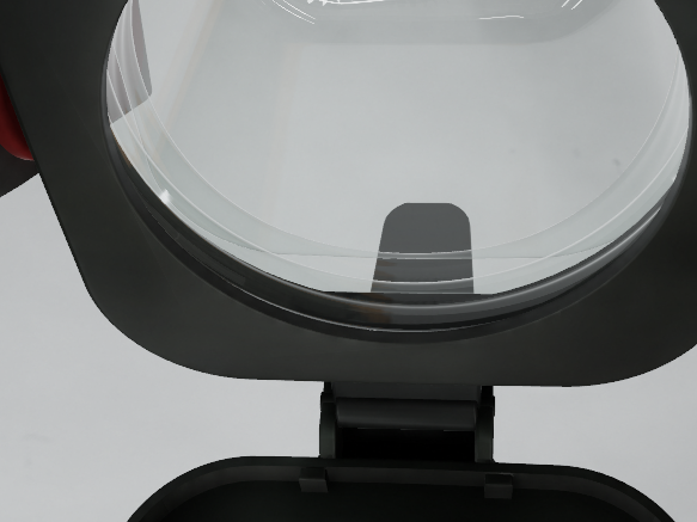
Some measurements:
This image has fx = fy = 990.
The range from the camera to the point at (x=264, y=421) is 12 inches.
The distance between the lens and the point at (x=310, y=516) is 5 inches.
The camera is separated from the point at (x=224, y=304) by 5 inches.
